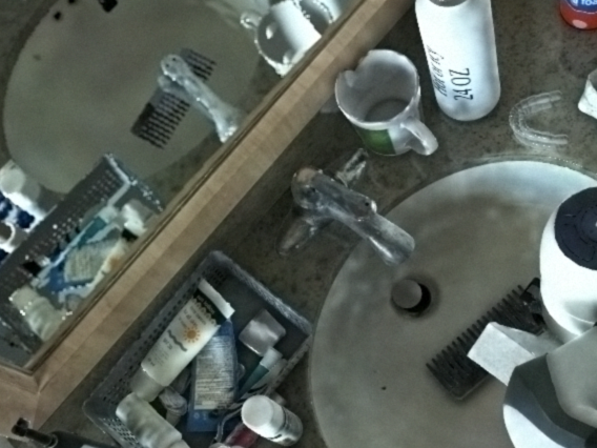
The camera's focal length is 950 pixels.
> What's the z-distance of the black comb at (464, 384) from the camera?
Its depth is about 1146 mm.
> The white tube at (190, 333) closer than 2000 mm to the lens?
yes
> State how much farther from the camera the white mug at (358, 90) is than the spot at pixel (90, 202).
by 218 mm
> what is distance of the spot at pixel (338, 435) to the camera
It's roughly 1104 mm from the lens.
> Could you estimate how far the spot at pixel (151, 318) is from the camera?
Depth: 1074 mm.
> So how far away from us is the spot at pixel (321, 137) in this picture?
About 1122 mm.
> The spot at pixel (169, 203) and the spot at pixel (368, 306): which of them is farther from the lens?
The spot at pixel (368, 306) sits farther back.
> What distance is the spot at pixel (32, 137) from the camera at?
Roughly 764 mm.
